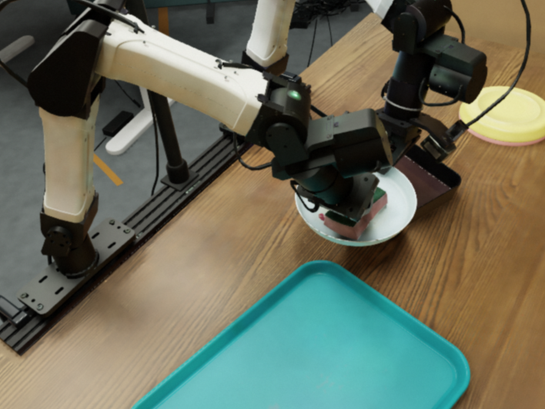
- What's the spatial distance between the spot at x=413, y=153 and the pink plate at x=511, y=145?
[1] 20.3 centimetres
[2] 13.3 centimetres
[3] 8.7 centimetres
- 1
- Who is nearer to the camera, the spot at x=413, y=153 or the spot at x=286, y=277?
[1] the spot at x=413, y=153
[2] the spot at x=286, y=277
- 2
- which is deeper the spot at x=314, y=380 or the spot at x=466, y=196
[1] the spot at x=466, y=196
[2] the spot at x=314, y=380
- 1
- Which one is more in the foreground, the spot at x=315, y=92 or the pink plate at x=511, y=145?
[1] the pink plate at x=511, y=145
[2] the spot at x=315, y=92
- 1
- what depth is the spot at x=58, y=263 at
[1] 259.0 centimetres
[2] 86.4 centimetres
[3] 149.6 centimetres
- 2
